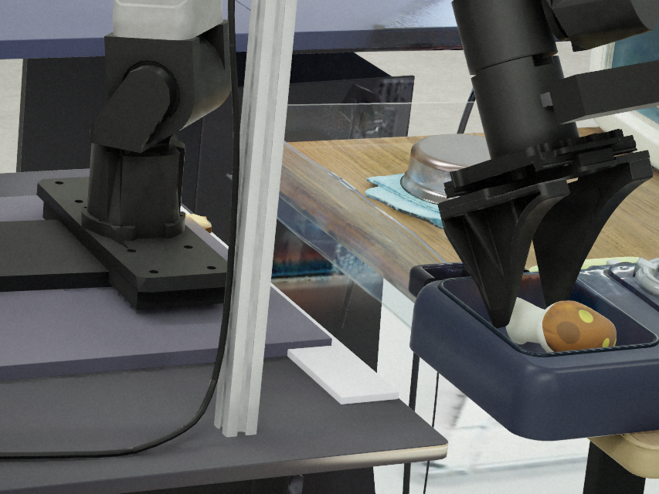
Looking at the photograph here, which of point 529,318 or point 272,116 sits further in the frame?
point 529,318

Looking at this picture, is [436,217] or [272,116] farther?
[436,217]

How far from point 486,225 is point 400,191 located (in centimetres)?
34.6

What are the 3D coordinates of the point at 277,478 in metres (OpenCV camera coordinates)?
(-0.030, 0.136, 1.671)

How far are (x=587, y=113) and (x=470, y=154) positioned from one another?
0.442 metres

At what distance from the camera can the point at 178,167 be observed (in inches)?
73.94

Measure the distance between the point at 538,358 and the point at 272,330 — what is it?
0.199 meters

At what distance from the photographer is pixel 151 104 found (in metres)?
1.829

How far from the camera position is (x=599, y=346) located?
1.754 metres

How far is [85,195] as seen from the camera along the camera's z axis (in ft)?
6.405

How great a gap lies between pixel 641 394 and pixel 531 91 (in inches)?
7.78

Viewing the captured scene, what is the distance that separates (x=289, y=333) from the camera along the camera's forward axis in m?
1.820

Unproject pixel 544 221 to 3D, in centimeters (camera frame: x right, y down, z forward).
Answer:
(13.7, -1.7, 180.9)

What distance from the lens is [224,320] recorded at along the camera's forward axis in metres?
1.659

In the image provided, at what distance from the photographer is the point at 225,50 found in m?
1.867

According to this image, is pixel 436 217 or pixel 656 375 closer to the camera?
pixel 656 375

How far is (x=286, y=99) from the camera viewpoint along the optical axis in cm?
161.8
